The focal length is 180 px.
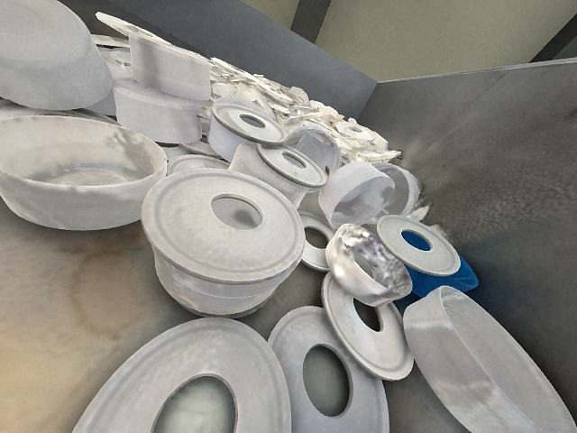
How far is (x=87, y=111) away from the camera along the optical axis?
0.407 feet

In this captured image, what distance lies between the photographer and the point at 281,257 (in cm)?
6.4

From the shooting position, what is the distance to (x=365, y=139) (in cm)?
20.9

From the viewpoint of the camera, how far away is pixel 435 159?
0.751ft

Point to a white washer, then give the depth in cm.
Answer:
(368, 344), 8.4 cm

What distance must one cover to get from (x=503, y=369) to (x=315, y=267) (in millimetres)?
113

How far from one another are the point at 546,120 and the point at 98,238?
289 mm

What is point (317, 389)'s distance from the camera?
0.228ft

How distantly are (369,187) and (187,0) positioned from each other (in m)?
0.888

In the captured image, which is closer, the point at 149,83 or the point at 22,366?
the point at 22,366

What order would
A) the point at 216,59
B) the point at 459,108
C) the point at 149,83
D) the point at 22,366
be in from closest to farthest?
the point at 22,366
the point at 149,83
the point at 216,59
the point at 459,108

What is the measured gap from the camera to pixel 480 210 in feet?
0.510

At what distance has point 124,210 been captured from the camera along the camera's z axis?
3.05 inches

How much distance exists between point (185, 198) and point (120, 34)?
0.516 meters

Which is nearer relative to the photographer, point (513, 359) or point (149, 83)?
point (513, 359)

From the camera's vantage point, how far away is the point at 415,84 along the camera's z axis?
0.360m

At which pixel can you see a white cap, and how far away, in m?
(509,396), 0.092 m

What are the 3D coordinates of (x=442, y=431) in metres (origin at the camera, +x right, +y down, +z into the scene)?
(0.065, 0.090, 0.077)

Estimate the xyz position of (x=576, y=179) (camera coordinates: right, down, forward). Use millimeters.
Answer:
(174, -23, 111)
